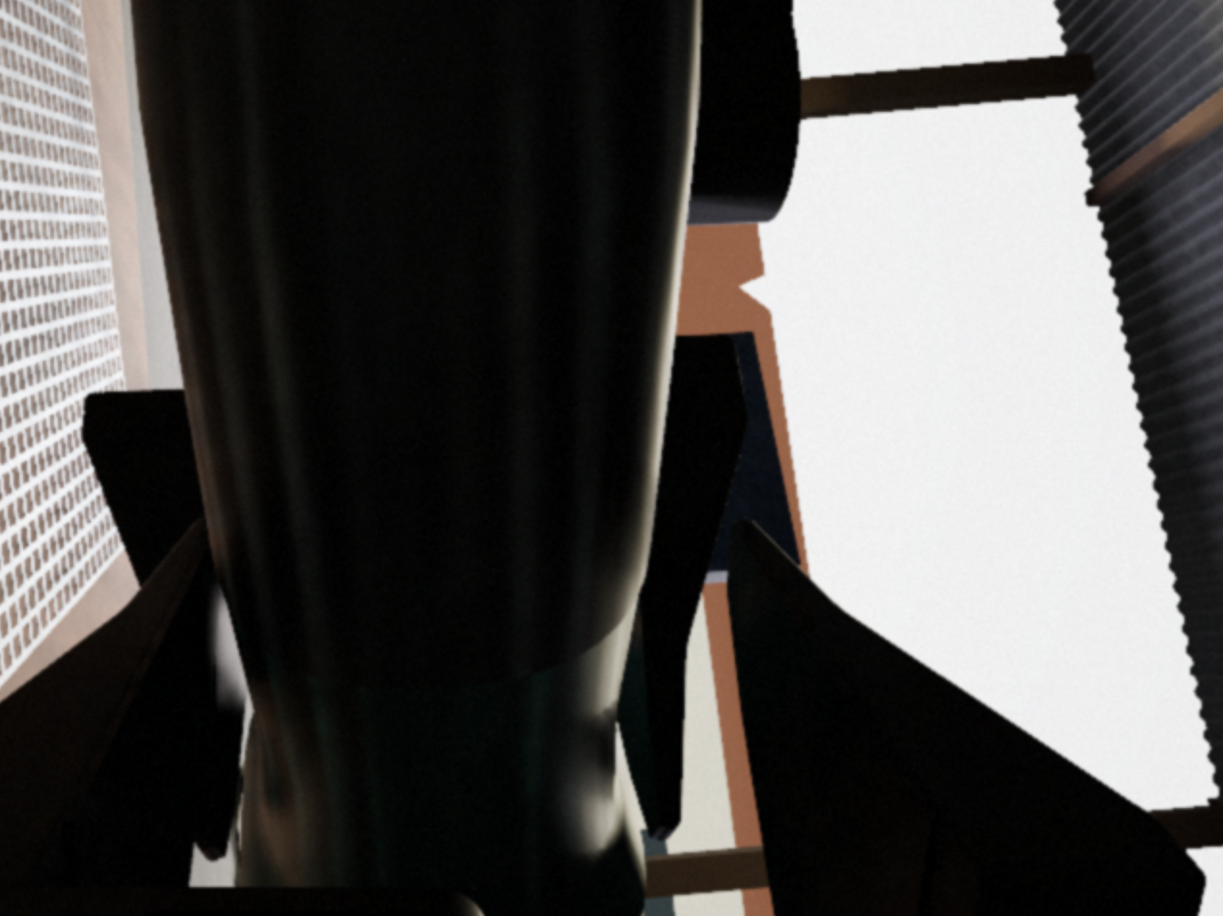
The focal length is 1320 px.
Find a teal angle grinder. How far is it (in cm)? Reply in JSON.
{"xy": [357, 0], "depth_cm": 9.9}
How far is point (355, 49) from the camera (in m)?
0.102
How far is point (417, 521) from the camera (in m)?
0.136
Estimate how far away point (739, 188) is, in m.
0.311
